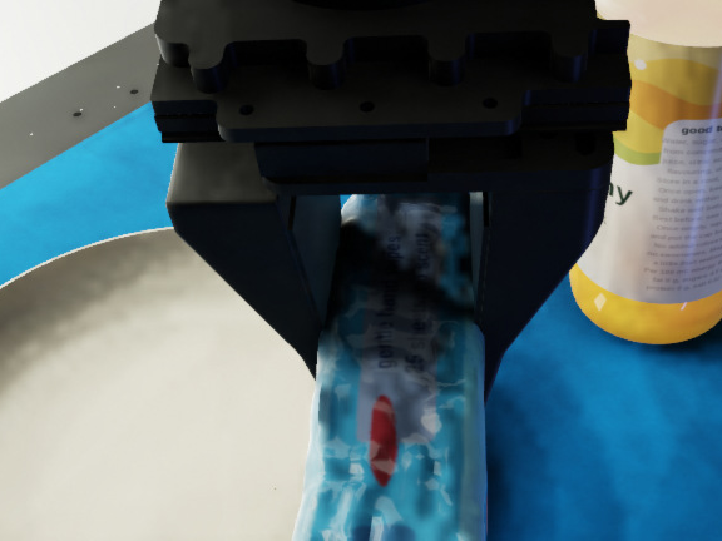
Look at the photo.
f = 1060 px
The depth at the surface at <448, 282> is 22.2 cm.
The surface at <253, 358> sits 41.3 cm from the camera.
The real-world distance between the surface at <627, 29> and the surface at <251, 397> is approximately 25.6 cm.
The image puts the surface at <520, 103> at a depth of 17.0 cm.
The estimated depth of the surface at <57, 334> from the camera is 42.5 cm.
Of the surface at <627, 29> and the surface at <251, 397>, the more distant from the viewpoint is the surface at <251, 397>.
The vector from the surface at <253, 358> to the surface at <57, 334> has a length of 8.1 cm.
